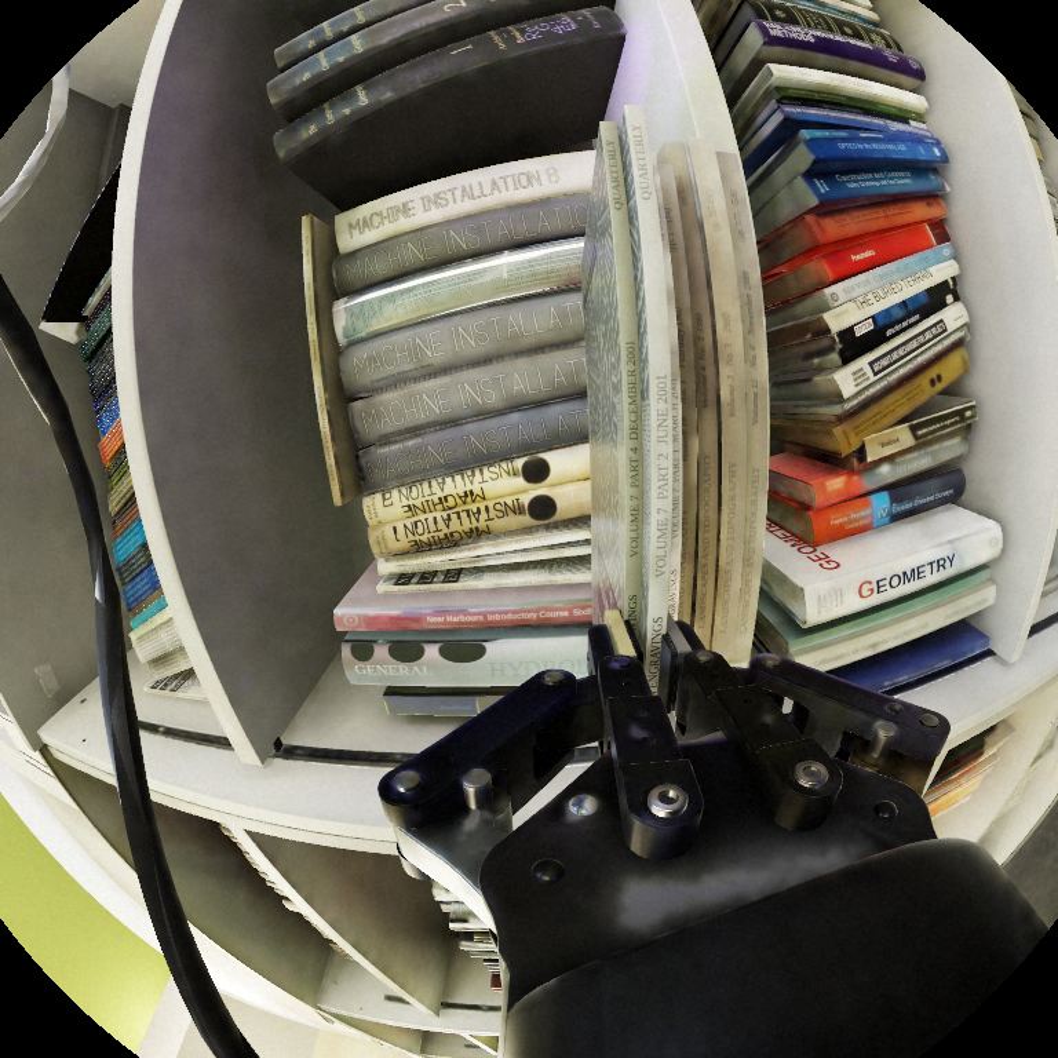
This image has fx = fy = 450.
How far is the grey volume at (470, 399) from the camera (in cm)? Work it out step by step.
Physical size ≈ 3.8 cm
Edge pixels: (464, 370), (475, 417)
Size in the image = √((475 - 464)² + (417 - 370)²) = 48 px
Distance from the camera = focal length × physical size / size in the image = 450 × 3.8 / 48 = 35.6 cm
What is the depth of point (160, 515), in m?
0.240
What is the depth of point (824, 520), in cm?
36.4
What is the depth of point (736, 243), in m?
0.149
